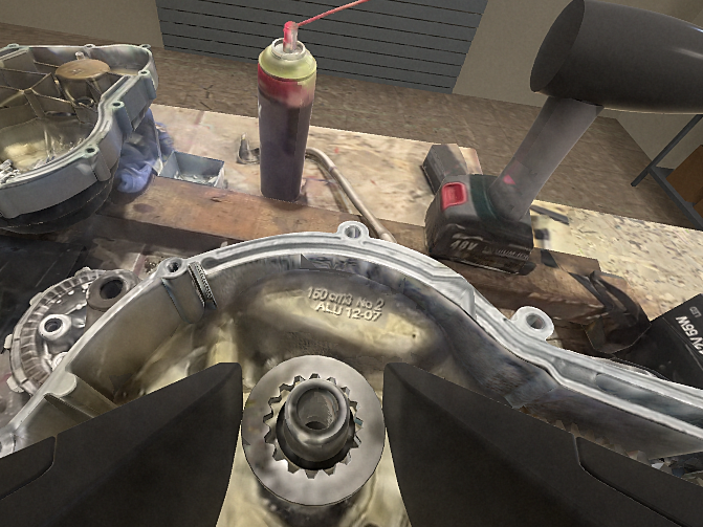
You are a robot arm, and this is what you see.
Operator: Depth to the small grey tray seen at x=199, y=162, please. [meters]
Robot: 0.411
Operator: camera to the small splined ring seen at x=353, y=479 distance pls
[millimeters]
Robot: 63
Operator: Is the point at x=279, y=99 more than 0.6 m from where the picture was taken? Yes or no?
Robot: No.
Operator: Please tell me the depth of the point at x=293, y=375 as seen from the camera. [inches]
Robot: 2.9
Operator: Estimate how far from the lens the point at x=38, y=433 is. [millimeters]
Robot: 92
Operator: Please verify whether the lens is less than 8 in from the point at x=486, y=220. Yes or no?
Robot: No.
